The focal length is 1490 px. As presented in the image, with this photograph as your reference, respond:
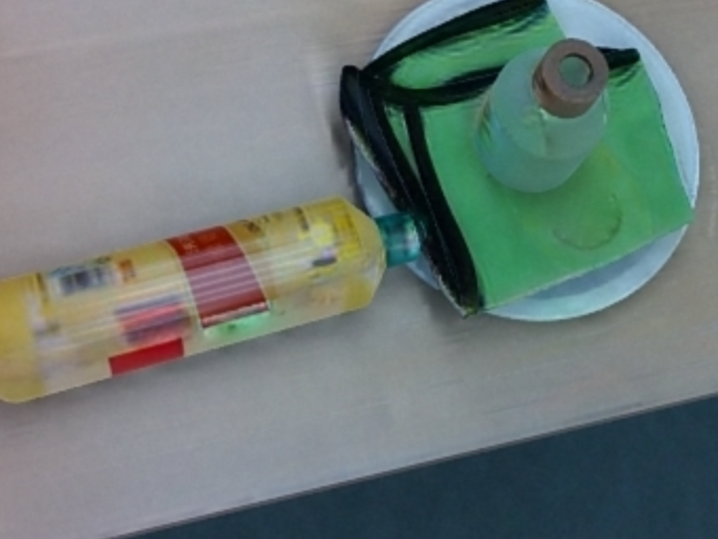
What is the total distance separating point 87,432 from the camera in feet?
2.588

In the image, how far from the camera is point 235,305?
2.492 ft

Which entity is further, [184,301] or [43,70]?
[43,70]

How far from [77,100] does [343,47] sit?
0.152 metres

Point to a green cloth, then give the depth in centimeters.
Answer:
(395, 132), 83.3 centimeters

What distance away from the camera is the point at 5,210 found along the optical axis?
0.814 m

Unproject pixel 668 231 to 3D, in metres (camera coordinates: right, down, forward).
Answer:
(0.173, -0.021, 0.824)

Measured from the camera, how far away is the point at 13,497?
0.775 m

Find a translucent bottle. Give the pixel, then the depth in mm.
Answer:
(552, 153), 781 mm

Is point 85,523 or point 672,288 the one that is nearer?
point 85,523

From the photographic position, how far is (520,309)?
0.823 meters

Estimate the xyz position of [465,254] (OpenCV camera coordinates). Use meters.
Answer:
(0.057, -0.008, 0.794)

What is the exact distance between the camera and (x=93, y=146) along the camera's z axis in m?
0.829

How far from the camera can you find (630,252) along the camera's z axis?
81.9 centimetres

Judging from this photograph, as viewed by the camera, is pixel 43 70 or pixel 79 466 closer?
pixel 79 466

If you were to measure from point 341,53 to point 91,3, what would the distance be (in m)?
0.140

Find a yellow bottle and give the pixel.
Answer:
(258, 263)

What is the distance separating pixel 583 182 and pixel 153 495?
11.50 inches

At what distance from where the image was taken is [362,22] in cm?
87.1

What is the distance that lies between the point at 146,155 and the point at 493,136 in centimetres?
19.0
